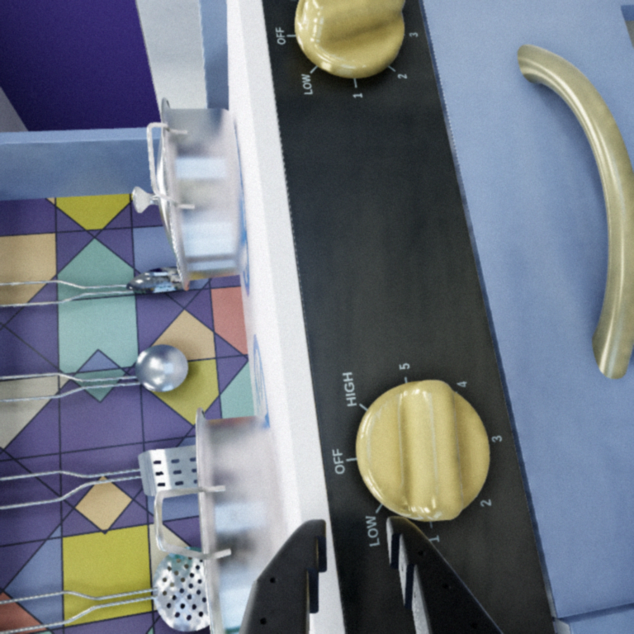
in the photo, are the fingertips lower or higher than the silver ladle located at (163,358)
Lower
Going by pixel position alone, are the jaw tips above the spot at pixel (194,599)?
Yes
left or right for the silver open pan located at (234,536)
Left
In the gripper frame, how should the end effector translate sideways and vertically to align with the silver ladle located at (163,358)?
Left 104 millimeters, down 68 millimeters
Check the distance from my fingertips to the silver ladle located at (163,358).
Roughly 248 millimeters
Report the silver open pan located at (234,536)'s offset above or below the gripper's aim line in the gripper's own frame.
Down 47 millimeters
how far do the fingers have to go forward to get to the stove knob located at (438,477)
Roughly 6 millimeters
